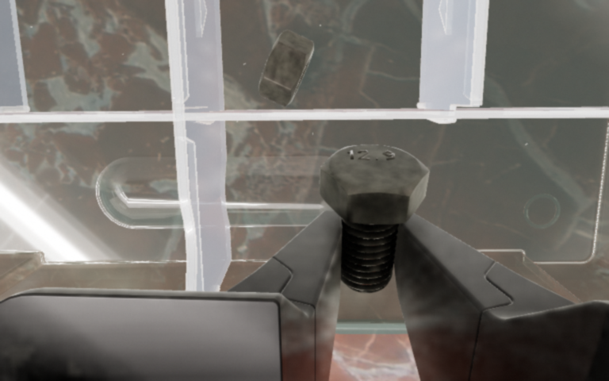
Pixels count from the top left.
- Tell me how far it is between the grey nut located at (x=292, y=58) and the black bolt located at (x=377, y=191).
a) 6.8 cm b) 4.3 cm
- a
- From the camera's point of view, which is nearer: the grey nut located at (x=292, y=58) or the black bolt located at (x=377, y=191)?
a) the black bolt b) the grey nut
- a
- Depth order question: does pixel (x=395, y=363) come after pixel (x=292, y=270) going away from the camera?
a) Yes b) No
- a
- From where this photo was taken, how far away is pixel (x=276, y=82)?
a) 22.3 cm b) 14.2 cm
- b
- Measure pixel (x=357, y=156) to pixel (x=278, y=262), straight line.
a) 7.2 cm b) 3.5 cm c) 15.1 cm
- b
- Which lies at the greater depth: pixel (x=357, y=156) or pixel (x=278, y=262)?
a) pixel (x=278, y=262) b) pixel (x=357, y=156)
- b
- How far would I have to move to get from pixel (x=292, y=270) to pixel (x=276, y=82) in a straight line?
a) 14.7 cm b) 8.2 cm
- b
